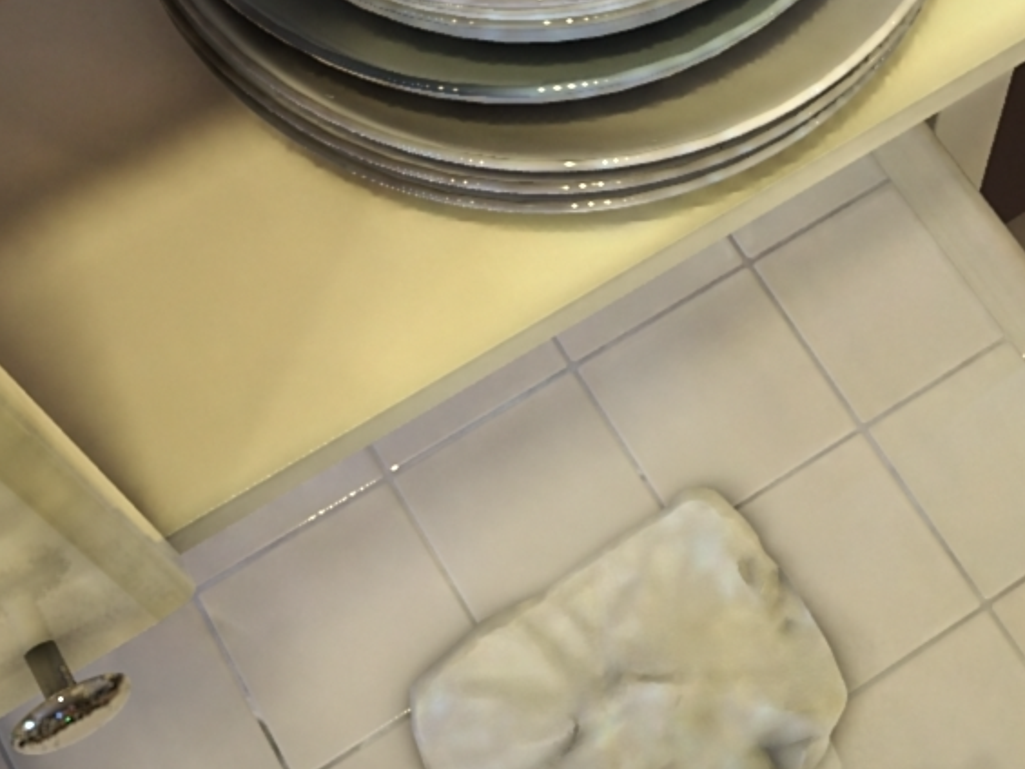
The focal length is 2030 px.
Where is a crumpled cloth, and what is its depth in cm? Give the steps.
Location: (715, 666)
Edge pixels: (439, 657), (834, 657)
Apparent size = 834 − 439 = 395 px
Real size ≈ 19.6 cm
Depth = focal length × real size / apparent size = 2030 × 19.6 / 395 = 100.7 cm
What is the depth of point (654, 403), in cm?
107.6
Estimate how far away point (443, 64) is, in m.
0.556
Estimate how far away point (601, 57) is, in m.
0.562
